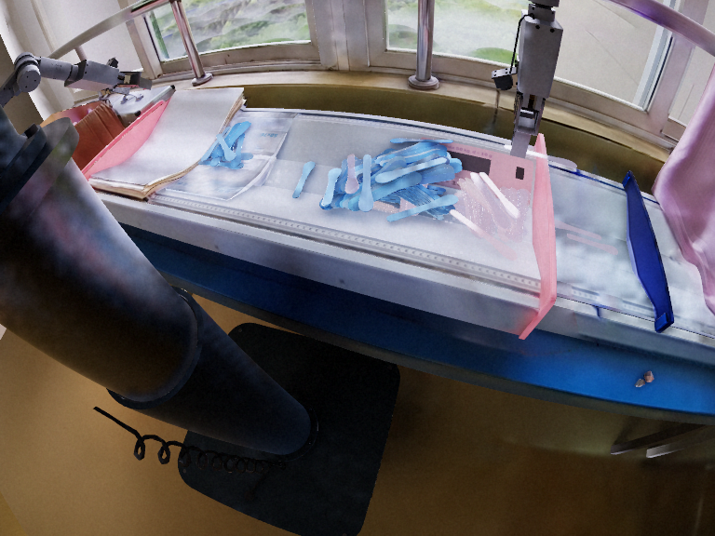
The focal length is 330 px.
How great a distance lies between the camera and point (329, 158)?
2.019 ft

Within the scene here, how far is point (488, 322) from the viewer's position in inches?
16.53

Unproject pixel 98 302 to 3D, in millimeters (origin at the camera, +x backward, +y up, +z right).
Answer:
(-181, -25, -184)

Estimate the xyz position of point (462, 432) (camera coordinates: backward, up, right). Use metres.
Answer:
(-0.931, -0.530, 0.338)

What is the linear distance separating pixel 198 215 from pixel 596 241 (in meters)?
0.733

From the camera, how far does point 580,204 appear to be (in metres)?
0.556

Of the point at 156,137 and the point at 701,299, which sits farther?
the point at 156,137

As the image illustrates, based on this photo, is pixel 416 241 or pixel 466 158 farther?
pixel 466 158

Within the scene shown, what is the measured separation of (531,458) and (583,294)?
75.6cm

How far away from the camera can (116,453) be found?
90.5 centimetres

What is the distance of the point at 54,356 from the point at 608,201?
87.8cm

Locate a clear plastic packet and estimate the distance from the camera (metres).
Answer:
(269, 127), 0.662 metres

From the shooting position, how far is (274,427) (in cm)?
52.1

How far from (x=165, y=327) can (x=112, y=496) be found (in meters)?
1.261

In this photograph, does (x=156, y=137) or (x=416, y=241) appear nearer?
(x=416, y=241)

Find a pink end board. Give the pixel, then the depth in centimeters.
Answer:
(547, 261), 36.8 centimeters

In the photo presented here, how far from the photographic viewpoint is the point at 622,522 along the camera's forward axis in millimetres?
622

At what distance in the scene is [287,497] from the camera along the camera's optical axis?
2.153 feet

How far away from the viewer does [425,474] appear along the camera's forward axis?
2.838 ft

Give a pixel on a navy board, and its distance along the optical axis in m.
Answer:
(649,263), 0.418 m
